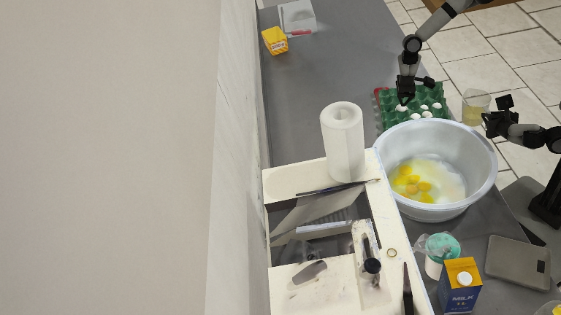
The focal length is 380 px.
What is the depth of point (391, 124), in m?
1.589
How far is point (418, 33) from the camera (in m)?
1.385
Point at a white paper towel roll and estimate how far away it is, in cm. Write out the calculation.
Position in the image: (350, 135)
Endpoints: (323, 143), (363, 140)
Apparent size = sqrt((363 - 323)^2 + (143 - 140)^2) = 40 px
Actual size ≈ 9.7 cm
Distance from the camera = focal length * actual size / apparent size = 380 * 9.7 / 40 = 92.1 cm
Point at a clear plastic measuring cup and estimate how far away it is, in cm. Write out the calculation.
Position in the image: (472, 117)
Endpoints: (476, 88), (476, 126)
Apparent size = 126 - 88 = 38 px
Actual size ≈ 13.3 cm
Distance from the camera = focal length * actual size / apparent size = 380 * 13.3 / 38 = 133.0 cm
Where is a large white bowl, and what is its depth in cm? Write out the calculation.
Position in the image: (419, 163)
Endpoints: (420, 118), (460, 212)
Apparent size = sqrt((460 - 420)^2 + (212 - 118)^2) = 102 px
Actual size ≈ 37.3 cm
Distance from the camera = focal length * actual size / apparent size = 380 * 37.3 / 102 = 139.0 cm
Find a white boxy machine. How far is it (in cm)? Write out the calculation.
Position in the image: (343, 264)
Endpoints: (266, 244), (405, 230)
Apparent size = sqrt((405 - 266)^2 + (244 - 230)^2) = 140 px
Actual size ≈ 33.7 cm
Distance from the camera = focal length * actual size / apparent size = 380 * 33.7 / 140 = 91.5 cm
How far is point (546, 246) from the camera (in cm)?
175.9
